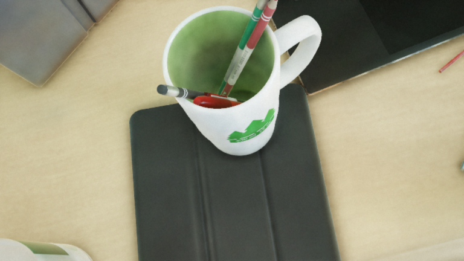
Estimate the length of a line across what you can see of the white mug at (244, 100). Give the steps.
True size ≈ 12.4 cm
Opposite edges: (203, 134), (320, 41)
Apparent size = √((320 - 203)² + (134 - 41)²) = 149 px
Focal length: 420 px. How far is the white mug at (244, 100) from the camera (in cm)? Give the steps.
Distance from the camera = focal length · true size / apparent size = 420 · 12.4 / 149 = 35.0 cm
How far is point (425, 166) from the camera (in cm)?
42.4
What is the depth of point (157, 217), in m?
0.427
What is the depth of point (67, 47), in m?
0.495
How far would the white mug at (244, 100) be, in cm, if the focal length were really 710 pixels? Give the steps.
Distance from the camera = focal length · true size / apparent size = 710 · 12.4 / 149 = 59.1 cm
